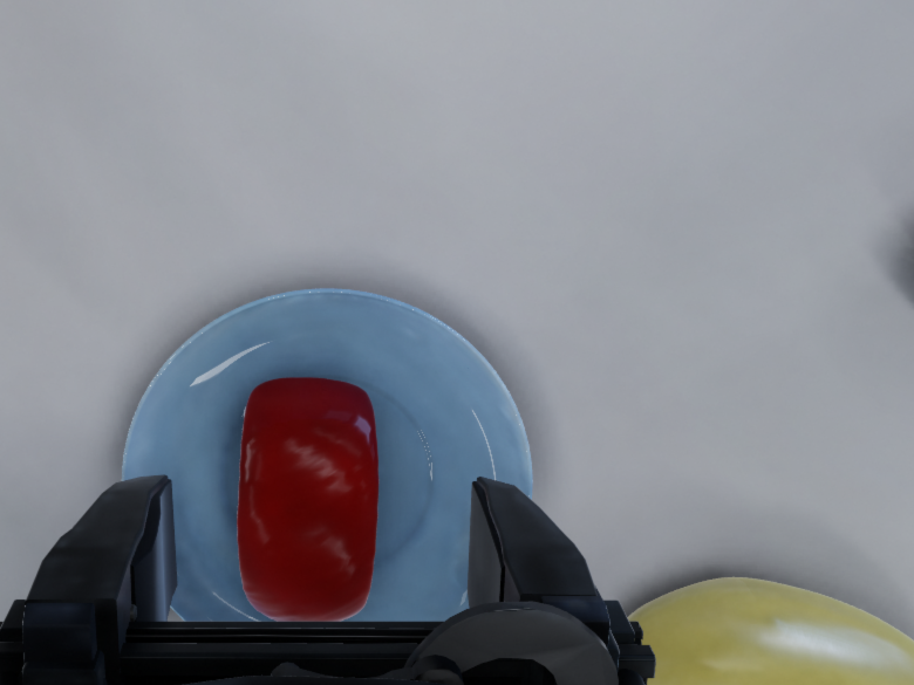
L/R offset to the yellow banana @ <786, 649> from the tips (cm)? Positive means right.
10.2

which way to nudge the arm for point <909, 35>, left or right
right

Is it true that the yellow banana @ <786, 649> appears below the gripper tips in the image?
yes

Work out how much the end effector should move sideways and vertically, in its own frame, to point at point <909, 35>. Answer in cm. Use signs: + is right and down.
(12.9, -9.1)

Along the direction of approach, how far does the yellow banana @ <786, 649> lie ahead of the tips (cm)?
1.9

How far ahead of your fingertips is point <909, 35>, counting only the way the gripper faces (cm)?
5.4

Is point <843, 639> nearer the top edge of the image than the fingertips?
no

